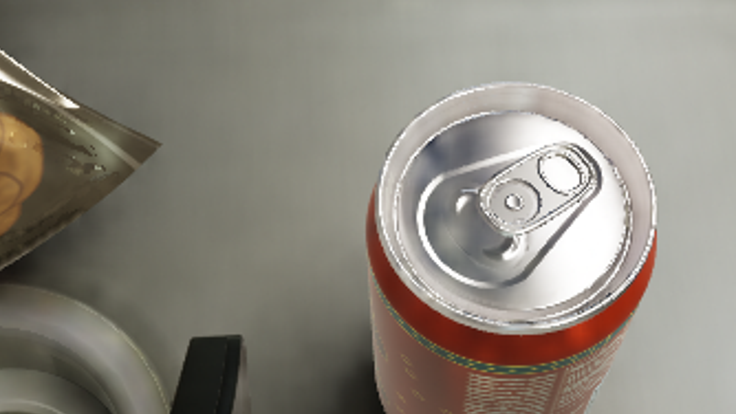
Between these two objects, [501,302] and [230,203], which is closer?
[501,302]

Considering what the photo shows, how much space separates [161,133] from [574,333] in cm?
17.3

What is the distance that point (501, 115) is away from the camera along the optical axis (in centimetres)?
24.2

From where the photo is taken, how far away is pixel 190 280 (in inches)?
13.35

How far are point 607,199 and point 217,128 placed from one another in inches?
6.18

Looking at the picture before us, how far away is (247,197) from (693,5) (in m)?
0.15

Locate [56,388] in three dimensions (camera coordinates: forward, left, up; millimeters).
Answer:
(358, 94, -55)

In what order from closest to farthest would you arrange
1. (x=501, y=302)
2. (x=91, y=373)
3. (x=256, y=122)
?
(x=501, y=302)
(x=91, y=373)
(x=256, y=122)

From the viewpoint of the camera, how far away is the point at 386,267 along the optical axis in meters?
0.23

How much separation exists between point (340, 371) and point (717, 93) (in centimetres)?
14.1

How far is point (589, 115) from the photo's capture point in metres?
0.24

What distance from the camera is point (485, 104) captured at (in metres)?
0.24

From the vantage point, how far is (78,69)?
0.37 metres

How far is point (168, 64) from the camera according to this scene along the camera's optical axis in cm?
36.7

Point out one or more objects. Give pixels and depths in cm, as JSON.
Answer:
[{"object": "red soda can", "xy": [472, 267], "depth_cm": 22.7}]

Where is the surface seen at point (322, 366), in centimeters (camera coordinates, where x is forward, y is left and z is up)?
(32.7, 1.2, -4.4)

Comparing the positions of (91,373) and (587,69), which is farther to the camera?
(587,69)

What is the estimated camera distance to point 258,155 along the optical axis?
35.5 cm
